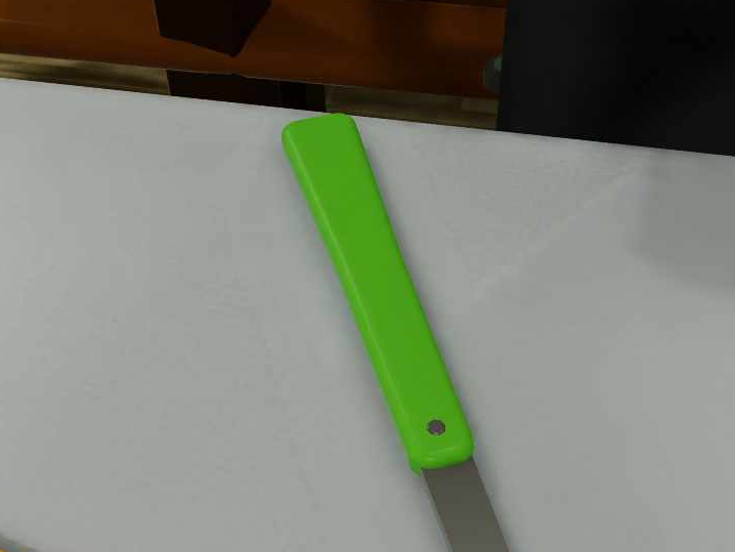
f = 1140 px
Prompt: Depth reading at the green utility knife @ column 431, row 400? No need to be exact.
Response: 24 centimetres or so.

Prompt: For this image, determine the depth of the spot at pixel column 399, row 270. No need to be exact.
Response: The spot at pixel column 399, row 270 sits about 27 centimetres away.

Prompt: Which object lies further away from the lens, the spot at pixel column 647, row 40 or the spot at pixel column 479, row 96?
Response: the spot at pixel column 479, row 96

